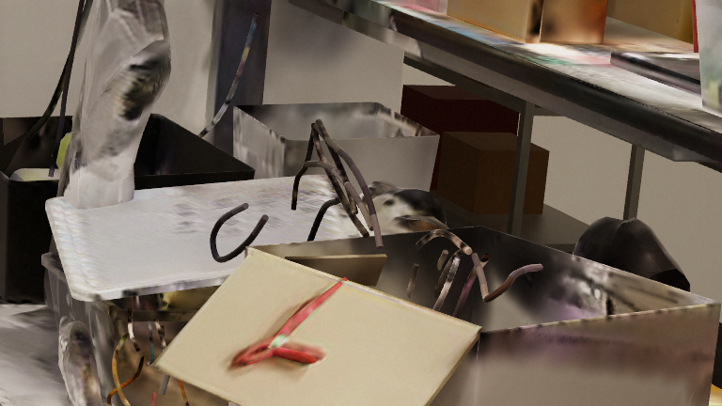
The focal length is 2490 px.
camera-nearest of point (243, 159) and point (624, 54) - Point (624, 54)
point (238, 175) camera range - 3.57 m
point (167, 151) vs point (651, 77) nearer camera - Point (651, 77)
